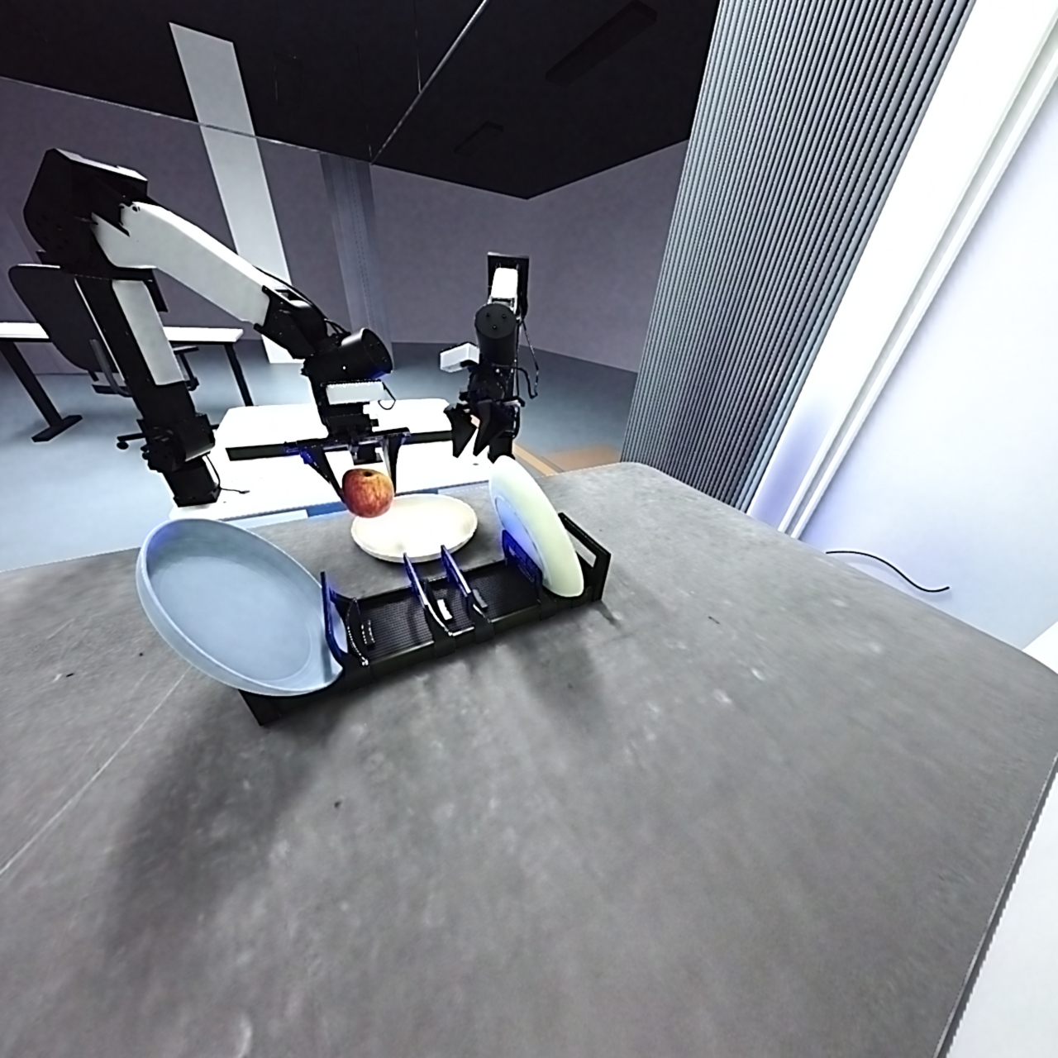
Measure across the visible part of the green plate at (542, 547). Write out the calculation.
Actual span ≈ 17.8 cm
Edges: (493, 465), (579, 594)
Apparent span = sqrt((579 - 493)^2 + (594 - 465)^2) = 155 px
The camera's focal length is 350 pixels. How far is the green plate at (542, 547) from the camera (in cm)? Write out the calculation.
Distance from the camera = focal length * actual span / apparent span = 350 * 17.8 / 155 = 40.2 cm
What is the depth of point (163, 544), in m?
0.29
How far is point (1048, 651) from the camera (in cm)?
69.1
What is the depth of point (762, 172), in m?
1.23
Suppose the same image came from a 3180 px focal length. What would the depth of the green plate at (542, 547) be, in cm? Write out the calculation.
Distance from the camera = focal length * actual span / apparent span = 3180 * 17.8 / 155 = 365.2 cm
